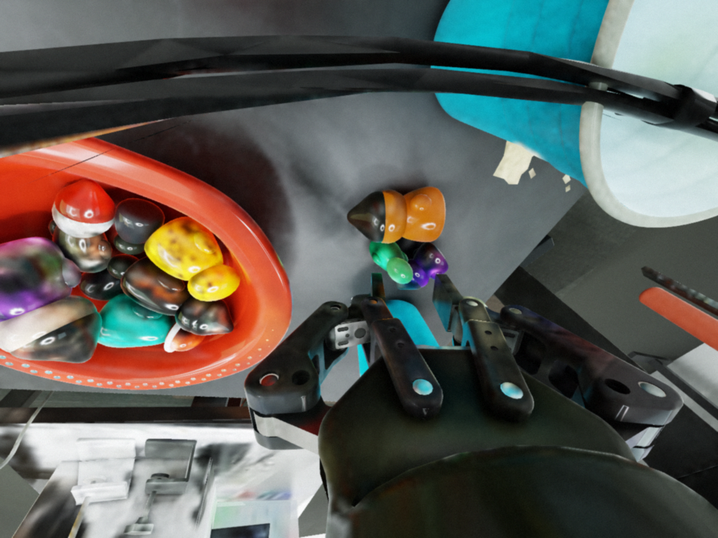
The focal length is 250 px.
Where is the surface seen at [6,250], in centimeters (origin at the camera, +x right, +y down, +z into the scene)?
(-16.1, -0.8, 11.3)

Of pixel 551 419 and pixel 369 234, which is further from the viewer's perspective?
pixel 369 234

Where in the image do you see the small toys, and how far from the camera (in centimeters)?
(40, 318), 11.8 centimeters

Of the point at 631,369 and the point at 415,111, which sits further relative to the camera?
the point at 415,111

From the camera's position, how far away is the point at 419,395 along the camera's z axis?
69 mm

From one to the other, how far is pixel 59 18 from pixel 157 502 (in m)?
0.71

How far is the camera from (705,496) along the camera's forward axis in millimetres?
252

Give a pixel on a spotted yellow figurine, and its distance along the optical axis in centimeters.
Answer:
[187,240], 14.2 centimeters

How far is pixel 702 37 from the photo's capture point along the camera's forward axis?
85 millimetres

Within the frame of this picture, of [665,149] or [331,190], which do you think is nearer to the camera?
[665,149]

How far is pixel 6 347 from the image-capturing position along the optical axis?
116 millimetres

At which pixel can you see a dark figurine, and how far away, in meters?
(142, 222), 0.137 meters

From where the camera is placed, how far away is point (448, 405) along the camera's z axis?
0.243 feet

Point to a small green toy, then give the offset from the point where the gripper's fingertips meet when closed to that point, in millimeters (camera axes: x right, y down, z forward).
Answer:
[386,255], offset (-13, -21, 6)

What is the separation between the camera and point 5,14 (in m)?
0.10

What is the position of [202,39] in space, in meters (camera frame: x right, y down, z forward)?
(-0.021, -0.030, 0.033)

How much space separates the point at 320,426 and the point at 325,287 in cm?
14.4

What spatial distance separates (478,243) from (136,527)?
27.04 inches

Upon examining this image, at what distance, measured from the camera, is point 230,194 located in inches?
6.18

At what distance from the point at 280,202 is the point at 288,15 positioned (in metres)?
0.09

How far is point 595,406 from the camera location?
79 millimetres
